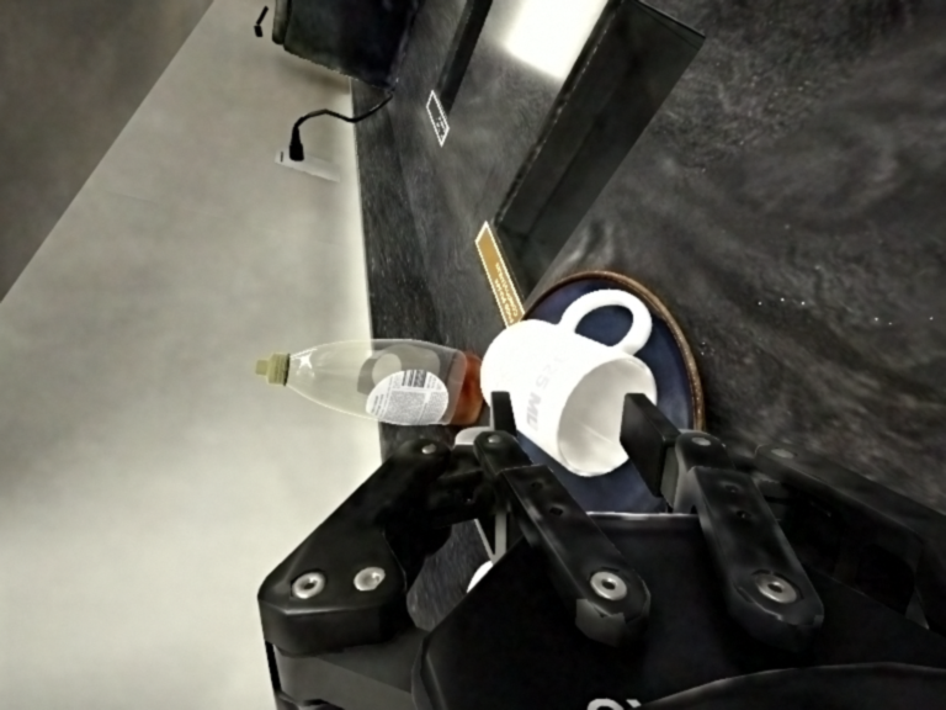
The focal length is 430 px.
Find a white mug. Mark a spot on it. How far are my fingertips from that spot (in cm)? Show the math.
Where the fingertips would meet: at (563, 415), depth ~ 16.6 cm
White mug: at (591, 377), depth ~ 32.4 cm
Ahead = object depth - fingertip depth = 32.4 - 16.6 = 15.8 cm
Right of the fingertips ~ 5.5 cm
Down from the fingertips ~ -0.6 cm
Distance = sqrt(ahead**2 + right**2 + down**2) = sqrt(15.8**2 + 5.5**2 + (-0.6)**2) = 16.7 cm
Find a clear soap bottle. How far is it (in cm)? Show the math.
Location: (426, 390)
Opposite edges: (383, 339), (383, 421)
Size in pixels = 421 - 339 = 82 px
Real size ~ 8.7 cm
Distance from the camera = focal length * real size / size in pixels = 430 * 8.7 / 82 = 45.6 cm
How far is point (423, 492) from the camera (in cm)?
11.1
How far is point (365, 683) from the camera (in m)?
0.065
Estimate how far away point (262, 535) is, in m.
0.368
